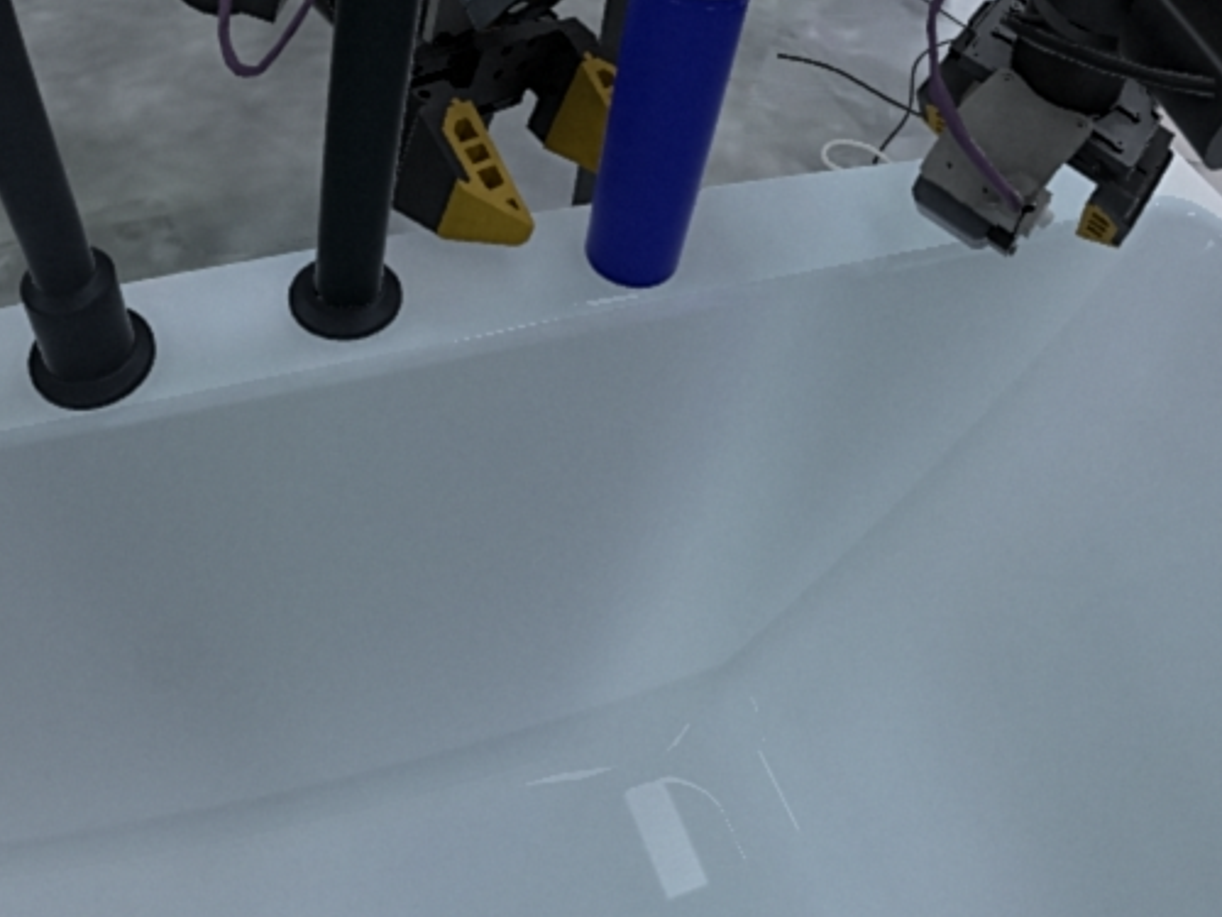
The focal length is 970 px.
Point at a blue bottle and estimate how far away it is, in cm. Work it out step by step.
Pixel: (656, 150)
Edges: (606, 121), (710, 144)
Size in the image = sqrt((710 - 606)^2 + (144 - 121)^2) = 107 px
Real size ≈ 4.2 cm
Distance = focal length * real size / size in the image = 970 * 4.2 / 107 = 38.1 cm
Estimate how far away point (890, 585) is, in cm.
68.3
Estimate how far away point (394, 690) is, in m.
0.59
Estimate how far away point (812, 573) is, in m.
0.68
